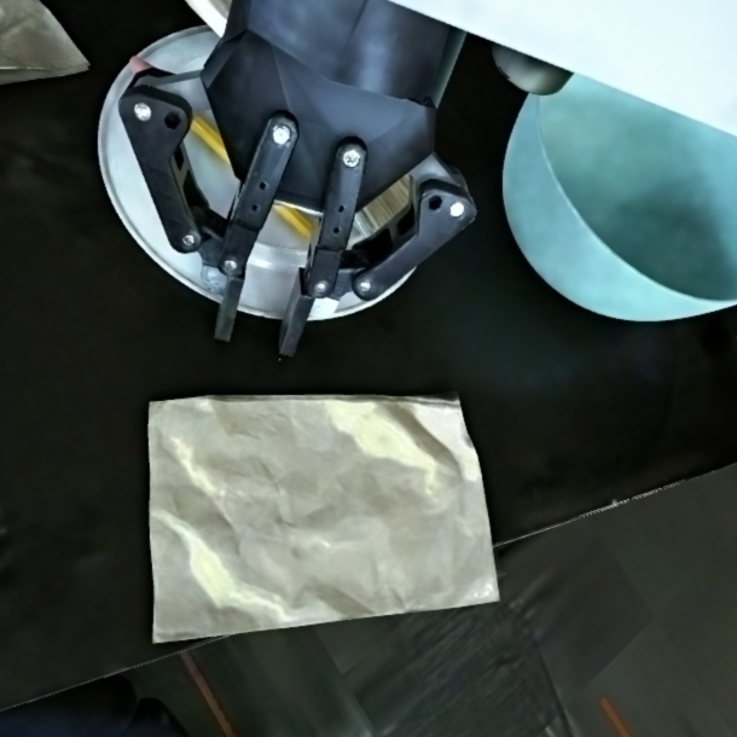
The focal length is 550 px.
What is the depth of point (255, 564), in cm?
24.3
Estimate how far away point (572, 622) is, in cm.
106.5
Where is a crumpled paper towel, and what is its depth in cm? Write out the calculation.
Location: (413, 537)
Edge pixels: (149, 522), (483, 485)
Size in the image = sqrt((483 - 149)**2 + (522 - 485)**2) = 336 px
Actual size ~ 16.4 cm
Distance from the camera = focal length * actual size / size in the image = 550 * 16.4 / 336 = 26.8 cm
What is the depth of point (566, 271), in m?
0.290
